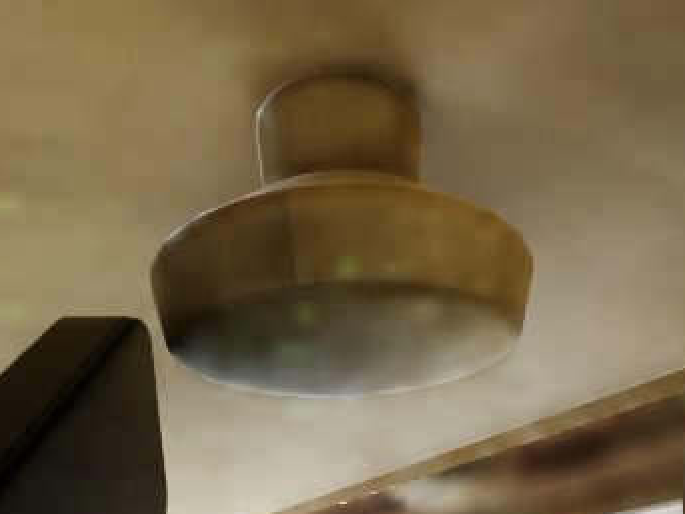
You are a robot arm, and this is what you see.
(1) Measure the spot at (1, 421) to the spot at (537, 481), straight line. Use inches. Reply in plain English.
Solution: The Euclidean distance from the spot at (1, 421) to the spot at (537, 481) measures 7.5 inches.
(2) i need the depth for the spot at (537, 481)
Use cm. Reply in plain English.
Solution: From the viewpoint of this photo, the spot at (537, 481) is 23.5 centimeters away.
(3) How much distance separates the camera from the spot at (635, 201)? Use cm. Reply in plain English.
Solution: Looking through the camera, the spot at (635, 201) is about 10.9 centimeters away.
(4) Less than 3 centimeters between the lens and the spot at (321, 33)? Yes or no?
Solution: no
